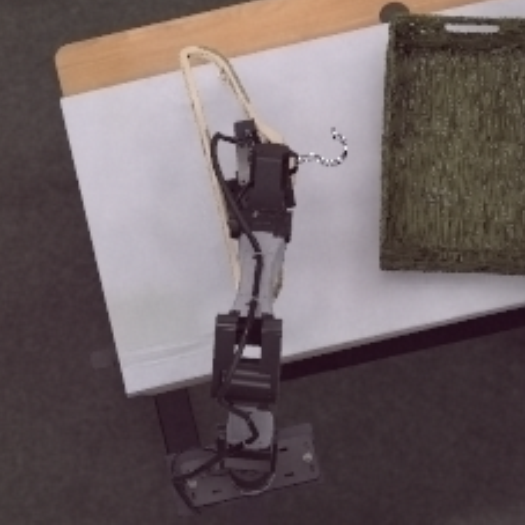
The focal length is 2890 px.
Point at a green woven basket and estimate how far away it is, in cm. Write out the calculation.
Position in the image: (435, 237)
Opposite edges: (467, 272), (473, 16)
Size in pixels = sqrt((473 - 467)**2 + (272 - 16)**2) = 256 px
Actual size ~ 40.2 cm
Distance from the camera = focal length * actual size / size in pixels = 2890 * 40.2 / 256 = 453.8 cm
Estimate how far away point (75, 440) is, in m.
5.019
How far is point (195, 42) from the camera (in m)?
4.609
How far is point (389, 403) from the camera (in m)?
5.011
